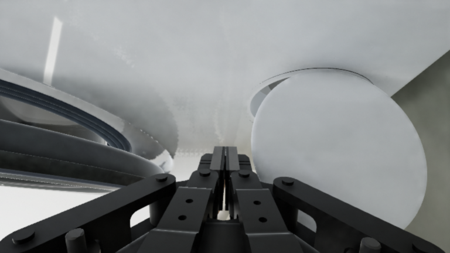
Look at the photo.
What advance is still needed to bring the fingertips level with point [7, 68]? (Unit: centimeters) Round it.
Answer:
Roughly 6 cm ahead of the tips.
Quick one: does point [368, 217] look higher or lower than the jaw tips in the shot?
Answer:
Point [368, 217] is lower in the shot.
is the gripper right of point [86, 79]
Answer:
yes
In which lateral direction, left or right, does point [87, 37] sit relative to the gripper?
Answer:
Left, as far as I can tell.
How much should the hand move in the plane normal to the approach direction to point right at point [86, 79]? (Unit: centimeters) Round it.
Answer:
It's 11 cm left and 5 cm up in the gripper's frame.
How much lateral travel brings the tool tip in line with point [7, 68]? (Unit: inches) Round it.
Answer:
About 7 in left, I think.
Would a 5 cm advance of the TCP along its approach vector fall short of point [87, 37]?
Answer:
no
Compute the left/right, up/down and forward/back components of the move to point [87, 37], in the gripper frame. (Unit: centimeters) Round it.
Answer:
The hand-frame displacement from the fingertips to point [87, 37] is 9 cm left, 7 cm up and 3 cm forward.
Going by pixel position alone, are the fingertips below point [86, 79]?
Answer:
Yes.
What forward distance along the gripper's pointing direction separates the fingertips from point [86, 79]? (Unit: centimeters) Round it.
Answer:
It's 6 cm.
